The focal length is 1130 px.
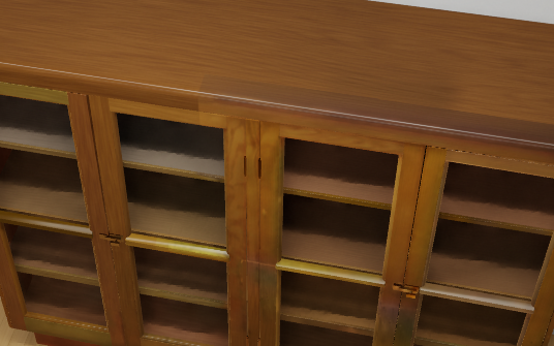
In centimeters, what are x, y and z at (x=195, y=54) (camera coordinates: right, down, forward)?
(-21.6, -31.5, 301.4)

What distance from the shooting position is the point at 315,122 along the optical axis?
290.7 cm

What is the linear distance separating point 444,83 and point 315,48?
13.91 inches

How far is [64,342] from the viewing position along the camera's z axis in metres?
4.059

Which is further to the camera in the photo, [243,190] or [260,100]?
[243,190]

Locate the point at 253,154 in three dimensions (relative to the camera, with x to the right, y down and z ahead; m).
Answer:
(-0.063, -0.050, 3.047)

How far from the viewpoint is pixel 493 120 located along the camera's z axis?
9.388 ft

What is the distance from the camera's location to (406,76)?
2963 mm

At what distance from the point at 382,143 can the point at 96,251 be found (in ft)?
3.539

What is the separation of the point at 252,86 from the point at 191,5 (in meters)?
0.363

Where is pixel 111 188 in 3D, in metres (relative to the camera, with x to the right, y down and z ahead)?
(-0.483, 0.045, 3.278)

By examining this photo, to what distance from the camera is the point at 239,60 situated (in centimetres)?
300.0

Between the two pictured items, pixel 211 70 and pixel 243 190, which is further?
pixel 243 190

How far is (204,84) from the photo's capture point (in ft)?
9.641

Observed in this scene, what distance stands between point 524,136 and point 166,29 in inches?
38.84

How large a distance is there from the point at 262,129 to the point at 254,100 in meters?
0.096

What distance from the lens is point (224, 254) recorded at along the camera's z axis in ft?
11.168

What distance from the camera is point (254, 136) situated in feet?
9.827

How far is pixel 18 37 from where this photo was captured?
3.053 m

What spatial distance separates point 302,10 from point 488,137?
2.130ft
